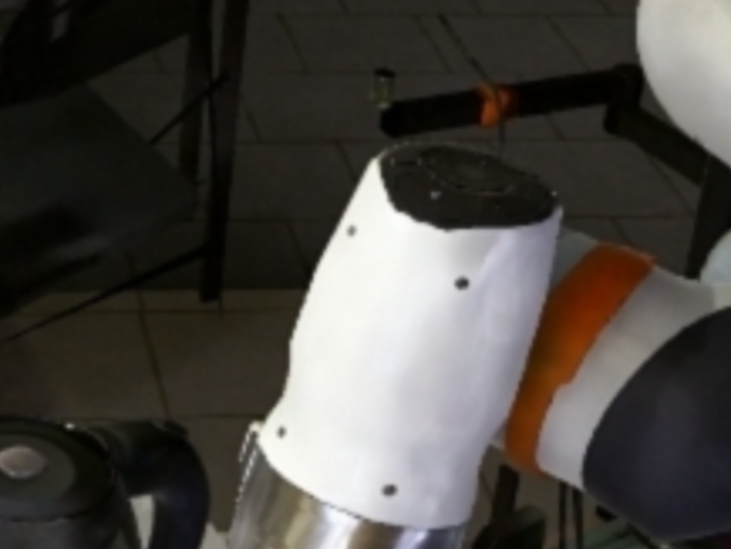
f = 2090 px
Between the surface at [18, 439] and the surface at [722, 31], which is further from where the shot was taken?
That would be the surface at [18, 439].
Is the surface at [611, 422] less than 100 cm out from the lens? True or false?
true
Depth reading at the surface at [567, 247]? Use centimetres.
Roughly 86.1 cm.
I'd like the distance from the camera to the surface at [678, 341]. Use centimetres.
82.4 cm or so.
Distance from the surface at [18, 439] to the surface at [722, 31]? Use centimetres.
It comes to 42.9 cm.
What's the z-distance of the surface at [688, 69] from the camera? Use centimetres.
98.5 cm.
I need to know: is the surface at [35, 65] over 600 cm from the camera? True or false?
false
